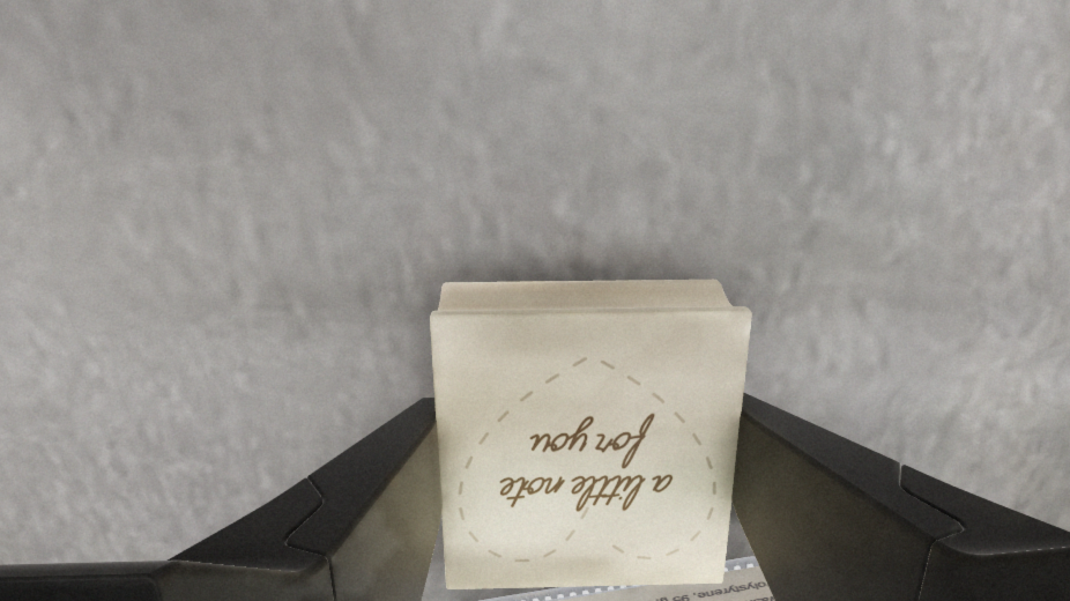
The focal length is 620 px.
Let me know the depth of the cream square block. Use inches. Reply in plain English. Approximately 4.0 inches.
What's the minimum gripper opening that fits around the cream square block (inches)? Reply in plain English. About 1.9 inches across.
